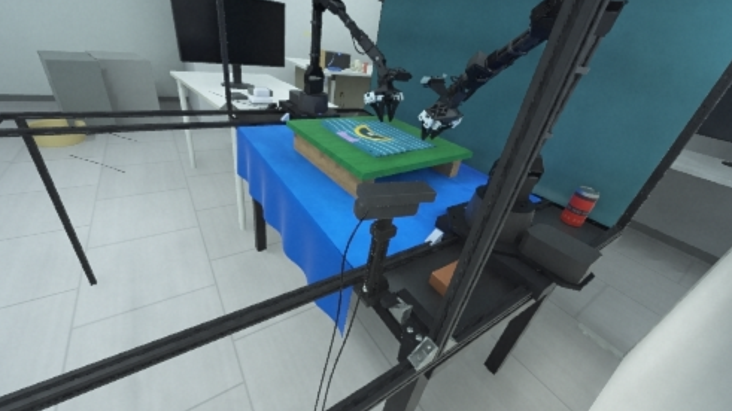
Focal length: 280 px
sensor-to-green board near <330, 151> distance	76 centimetres
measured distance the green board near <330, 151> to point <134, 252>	133 centimetres
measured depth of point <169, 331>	112 centimetres
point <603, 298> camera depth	167 centimetres
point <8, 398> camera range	28 centimetres
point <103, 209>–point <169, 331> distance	108 centimetres
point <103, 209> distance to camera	167 centimetres
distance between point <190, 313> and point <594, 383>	171 centimetres
